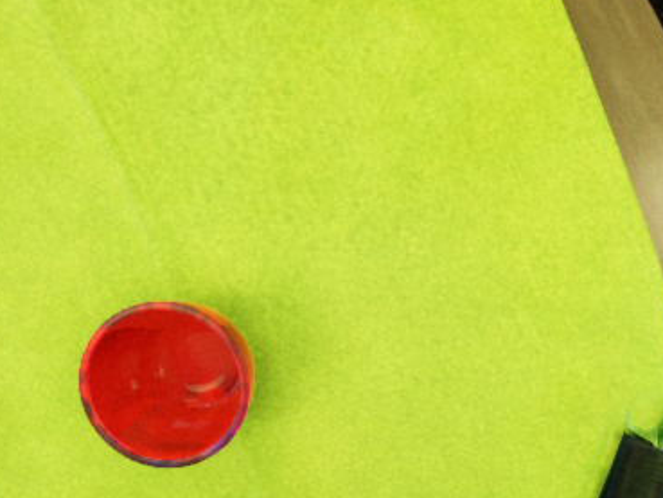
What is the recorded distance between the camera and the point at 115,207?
164 millimetres

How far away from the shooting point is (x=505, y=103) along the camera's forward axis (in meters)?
0.142

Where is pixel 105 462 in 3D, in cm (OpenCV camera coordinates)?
(-7.5, 7.5, 17.0)

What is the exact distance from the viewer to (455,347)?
149 mm

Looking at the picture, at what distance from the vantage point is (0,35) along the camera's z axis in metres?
0.166

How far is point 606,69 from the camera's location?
0.455ft

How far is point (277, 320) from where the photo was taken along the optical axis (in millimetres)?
158

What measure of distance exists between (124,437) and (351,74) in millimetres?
127

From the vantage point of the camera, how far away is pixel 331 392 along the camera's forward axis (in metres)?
0.156

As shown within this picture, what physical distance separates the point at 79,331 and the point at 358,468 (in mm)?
104

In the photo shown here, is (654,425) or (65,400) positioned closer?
(654,425)

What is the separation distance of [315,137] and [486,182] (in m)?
0.056

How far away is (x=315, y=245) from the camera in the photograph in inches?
6.07

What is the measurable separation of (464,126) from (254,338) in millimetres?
97

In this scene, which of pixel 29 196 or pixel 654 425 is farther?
pixel 29 196

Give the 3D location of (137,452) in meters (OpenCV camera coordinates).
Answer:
(-0.052, 0.058, 0.137)

